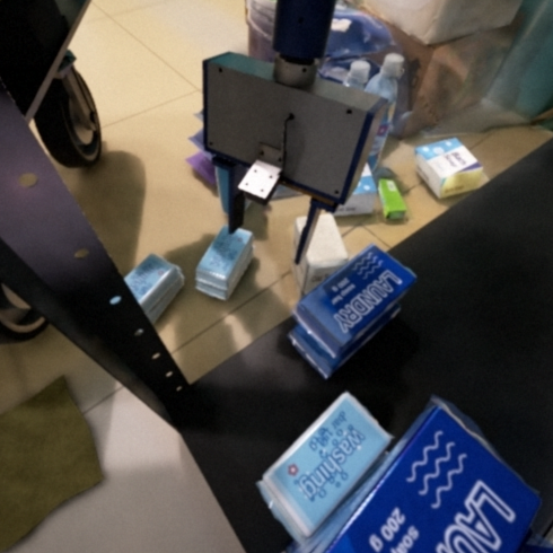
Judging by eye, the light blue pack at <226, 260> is 504 millimetres from the camera.
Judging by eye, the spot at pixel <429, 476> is 185 millimetres from the camera.
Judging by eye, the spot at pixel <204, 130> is 331 millimetres from the camera.
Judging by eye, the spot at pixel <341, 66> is 610 millimetres from the camera.
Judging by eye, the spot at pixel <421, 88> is 662 millimetres from the camera.
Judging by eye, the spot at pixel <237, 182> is 373 millimetres from the camera.
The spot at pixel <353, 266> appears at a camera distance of 375 millimetres.
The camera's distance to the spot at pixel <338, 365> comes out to 374 millimetres.
